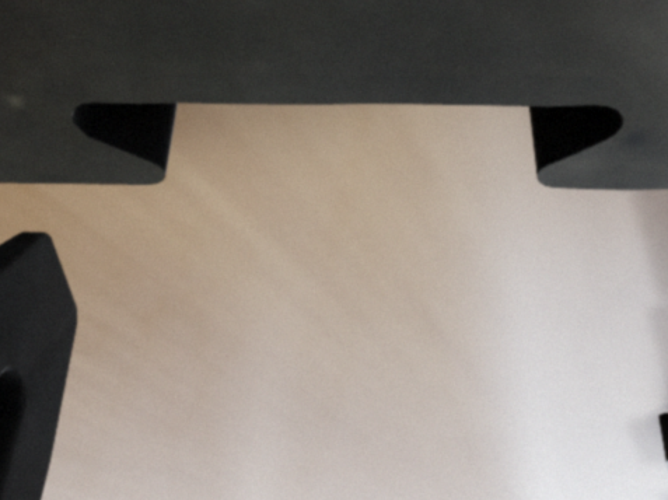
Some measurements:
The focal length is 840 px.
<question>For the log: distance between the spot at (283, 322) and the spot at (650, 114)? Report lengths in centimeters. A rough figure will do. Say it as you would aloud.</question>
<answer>Sixteen centimetres.</answer>
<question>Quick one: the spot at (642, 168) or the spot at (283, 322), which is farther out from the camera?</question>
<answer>The spot at (283, 322).</answer>
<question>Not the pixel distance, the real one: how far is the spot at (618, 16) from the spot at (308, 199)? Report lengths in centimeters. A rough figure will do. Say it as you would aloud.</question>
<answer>Eleven centimetres.</answer>
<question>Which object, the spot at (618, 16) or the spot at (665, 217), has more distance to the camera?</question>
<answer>The spot at (665, 217).</answer>
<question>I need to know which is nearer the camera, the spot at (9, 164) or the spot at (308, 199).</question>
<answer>The spot at (9, 164).</answer>
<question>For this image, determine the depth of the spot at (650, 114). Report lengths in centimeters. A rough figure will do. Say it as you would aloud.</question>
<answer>Ten centimetres.</answer>
